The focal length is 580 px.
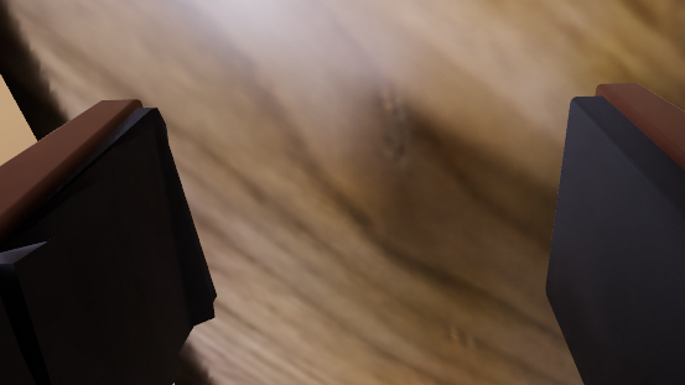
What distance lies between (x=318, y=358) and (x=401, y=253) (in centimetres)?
3.0

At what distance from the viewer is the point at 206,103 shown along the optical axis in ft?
0.343

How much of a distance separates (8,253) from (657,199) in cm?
4.3

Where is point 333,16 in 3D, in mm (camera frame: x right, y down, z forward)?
(-1, -29, 96)

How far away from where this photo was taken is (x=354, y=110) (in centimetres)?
10.1

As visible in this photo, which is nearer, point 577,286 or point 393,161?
point 577,286

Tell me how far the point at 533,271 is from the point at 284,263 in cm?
4.7

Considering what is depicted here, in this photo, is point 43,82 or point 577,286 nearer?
point 577,286

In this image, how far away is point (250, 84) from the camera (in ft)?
0.335

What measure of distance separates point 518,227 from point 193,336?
70mm

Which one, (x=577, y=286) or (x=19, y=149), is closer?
(x=577, y=286)

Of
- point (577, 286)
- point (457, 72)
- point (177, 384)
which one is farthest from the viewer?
point (177, 384)

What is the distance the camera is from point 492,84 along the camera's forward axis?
0.096 m

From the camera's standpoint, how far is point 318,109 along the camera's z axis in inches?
4.01

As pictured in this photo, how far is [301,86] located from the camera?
0.101 m

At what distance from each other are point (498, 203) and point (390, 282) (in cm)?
2.6

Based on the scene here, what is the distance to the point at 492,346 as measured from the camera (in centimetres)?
11.3

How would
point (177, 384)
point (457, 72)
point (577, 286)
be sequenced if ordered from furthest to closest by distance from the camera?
point (177, 384), point (457, 72), point (577, 286)

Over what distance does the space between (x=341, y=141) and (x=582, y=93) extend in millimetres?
41

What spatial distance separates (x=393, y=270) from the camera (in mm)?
110

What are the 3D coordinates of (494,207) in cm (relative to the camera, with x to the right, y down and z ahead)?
(2.7, 0.3, 10.3)

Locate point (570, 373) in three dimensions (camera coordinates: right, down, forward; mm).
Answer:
(46, 36, 112)

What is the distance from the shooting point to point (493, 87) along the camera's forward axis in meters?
0.096
